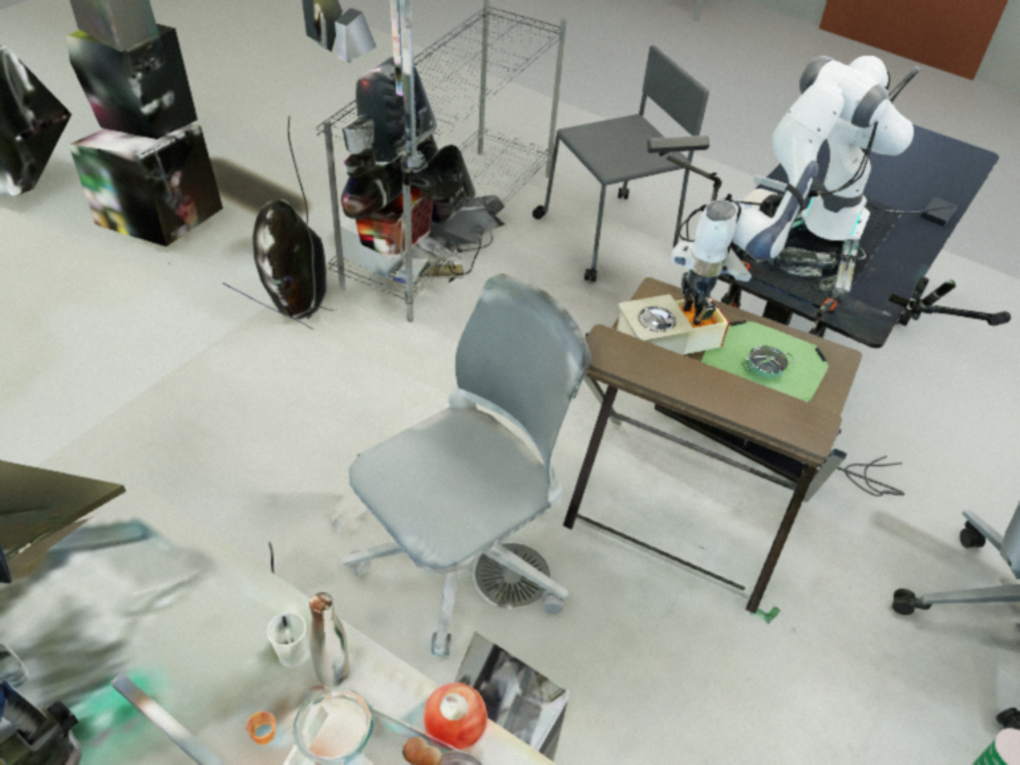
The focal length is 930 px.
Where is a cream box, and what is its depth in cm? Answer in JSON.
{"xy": [708, 336], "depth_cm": 242.0}
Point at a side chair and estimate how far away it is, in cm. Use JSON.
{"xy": [620, 141], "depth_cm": 370.1}
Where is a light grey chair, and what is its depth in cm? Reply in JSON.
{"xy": [450, 466], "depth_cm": 244.3}
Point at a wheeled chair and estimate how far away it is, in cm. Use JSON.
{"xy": [907, 599], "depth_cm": 272.0}
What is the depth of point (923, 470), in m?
3.165
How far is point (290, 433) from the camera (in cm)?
311.0
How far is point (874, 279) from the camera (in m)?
2.702
